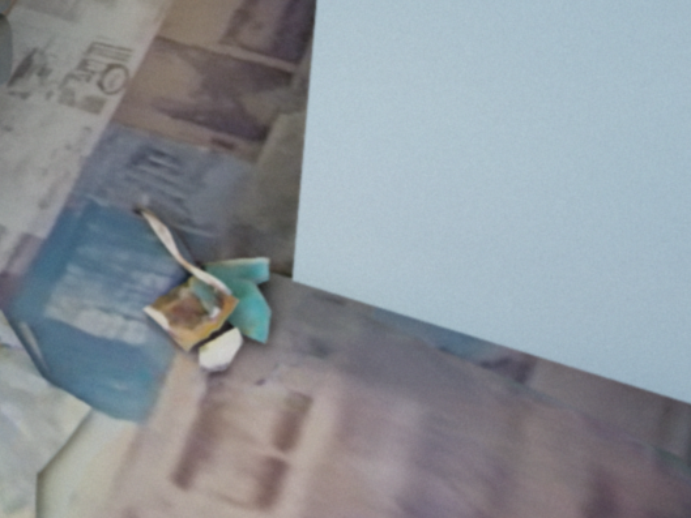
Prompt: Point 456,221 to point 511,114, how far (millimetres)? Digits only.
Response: 157

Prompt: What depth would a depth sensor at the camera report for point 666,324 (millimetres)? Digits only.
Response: 1061

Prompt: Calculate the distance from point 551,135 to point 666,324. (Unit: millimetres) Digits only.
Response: 261

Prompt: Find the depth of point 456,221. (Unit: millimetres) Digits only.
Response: 1029

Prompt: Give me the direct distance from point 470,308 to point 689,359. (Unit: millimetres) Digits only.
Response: 212

